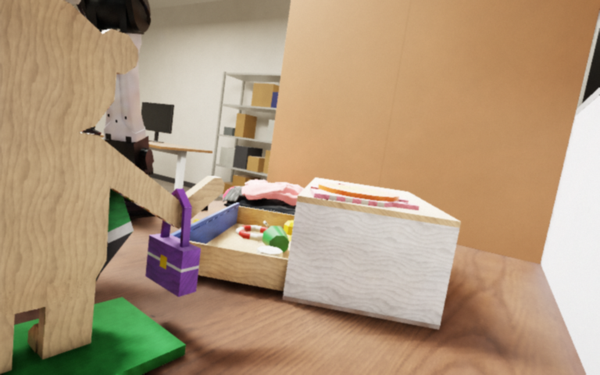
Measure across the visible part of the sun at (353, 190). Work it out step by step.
True size ≈ 11.0 cm
Edge pixels: (318, 185), (399, 198)
Size in pixels = sqrt((399 - 318)^2 + (198 - 185)^2) = 82 px
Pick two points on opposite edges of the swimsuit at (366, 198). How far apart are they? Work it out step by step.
True size ≈ 14.2 cm
Edge pixels: (310, 190), (418, 207)
Size in pixels = sqrt((418 - 310)^2 + (207 - 190)^2) = 109 px
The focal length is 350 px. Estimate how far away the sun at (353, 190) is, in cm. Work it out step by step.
Distance from the camera = focal length * true size / size in pixels = 350 * 11.0 / 82 = 47.0 cm
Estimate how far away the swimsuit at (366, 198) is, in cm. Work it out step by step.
Distance from the camera = focal length * true size / size in pixels = 350 * 14.2 / 109 = 45.6 cm
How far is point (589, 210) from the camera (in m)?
0.500
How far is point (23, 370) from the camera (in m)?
0.246
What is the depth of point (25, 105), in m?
0.224
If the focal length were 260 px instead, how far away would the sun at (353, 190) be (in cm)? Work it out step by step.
Distance from the camera = focal length * true size / size in pixels = 260 * 11.0 / 82 = 34.9 cm
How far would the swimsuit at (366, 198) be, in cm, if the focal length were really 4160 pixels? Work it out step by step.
Distance from the camera = focal length * true size / size in pixels = 4160 * 14.2 / 109 = 541.9 cm
